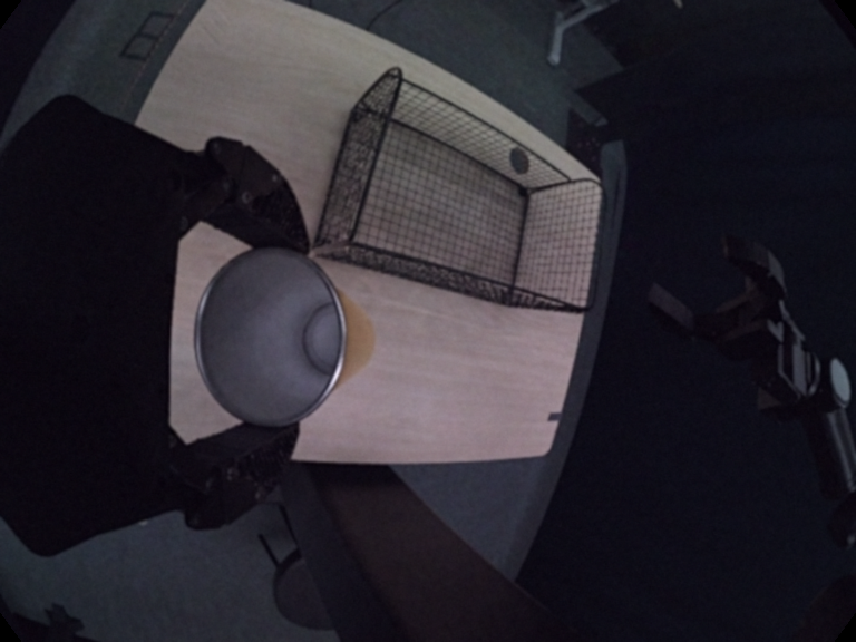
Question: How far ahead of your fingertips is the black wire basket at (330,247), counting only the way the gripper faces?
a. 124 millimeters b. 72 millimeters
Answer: a. 124 millimeters

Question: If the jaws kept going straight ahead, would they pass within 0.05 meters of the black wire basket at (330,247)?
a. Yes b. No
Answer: b. No

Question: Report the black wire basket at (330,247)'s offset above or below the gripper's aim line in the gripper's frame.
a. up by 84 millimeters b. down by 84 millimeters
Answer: a. up by 84 millimeters

